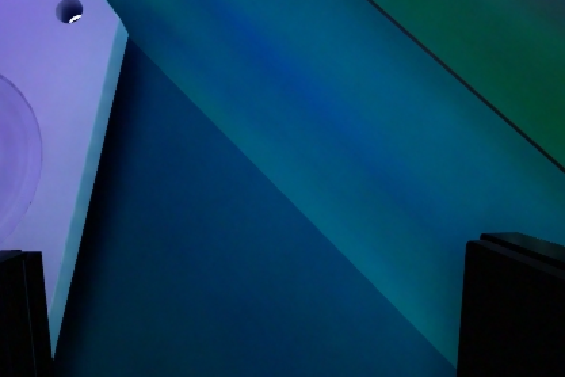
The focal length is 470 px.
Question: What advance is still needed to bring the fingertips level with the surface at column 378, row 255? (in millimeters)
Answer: Around 35 millimeters forward.

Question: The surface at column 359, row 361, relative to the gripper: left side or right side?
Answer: Right, as far as I can tell.

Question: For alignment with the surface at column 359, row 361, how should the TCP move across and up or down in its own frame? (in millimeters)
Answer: The alignment correction needed for the surface at column 359, row 361 in the end effector's frame is 26 millimeters to the right and 21 millimeters down.

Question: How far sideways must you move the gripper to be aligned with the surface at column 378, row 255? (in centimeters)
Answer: For the surface at column 378, row 255: 3.2 centimeters to the right.

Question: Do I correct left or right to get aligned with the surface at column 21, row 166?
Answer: Easy: left.

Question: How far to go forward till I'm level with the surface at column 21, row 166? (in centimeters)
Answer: The surface at column 21, row 166: 4.2 centimeters.

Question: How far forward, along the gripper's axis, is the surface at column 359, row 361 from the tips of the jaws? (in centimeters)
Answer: Around 2.6 centimeters to go.

